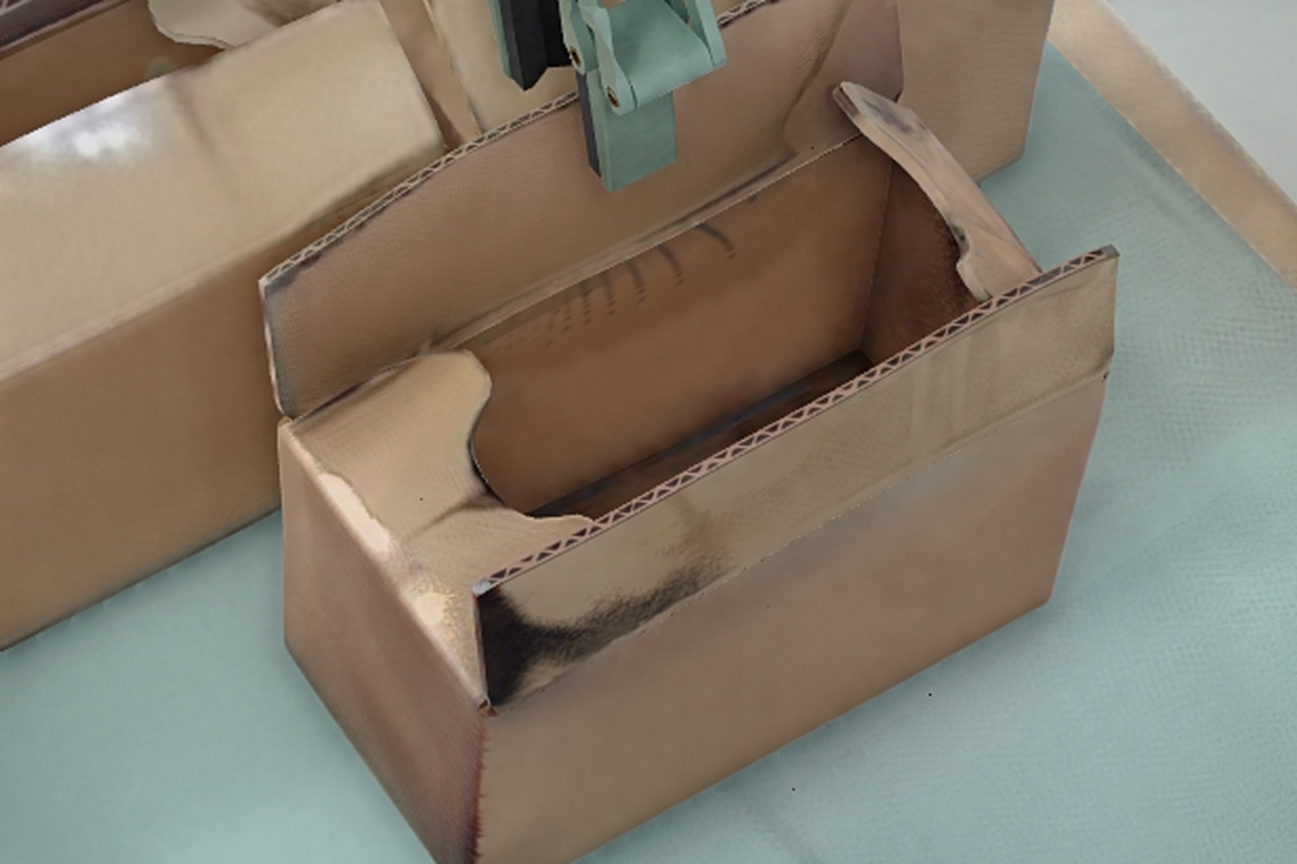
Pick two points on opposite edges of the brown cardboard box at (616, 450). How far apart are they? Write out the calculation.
Real size ≈ 25.6 cm
Opposite edges: (284, 633), (1015, 231)
Size in pixels = sqrt((1015 - 284)^2 + (633 - 231)^2) = 834 px
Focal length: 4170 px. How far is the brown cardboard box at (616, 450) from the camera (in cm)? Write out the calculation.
Depth = focal length * real size / size in pixels = 4170 * 25.6 / 834 = 128.0 cm
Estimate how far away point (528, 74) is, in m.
1.192
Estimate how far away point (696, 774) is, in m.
1.274
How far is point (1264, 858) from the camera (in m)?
1.292
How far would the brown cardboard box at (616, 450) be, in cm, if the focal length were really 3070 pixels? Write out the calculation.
Depth = focal length * real size / size in pixels = 3070 * 25.6 / 834 = 94.2 cm
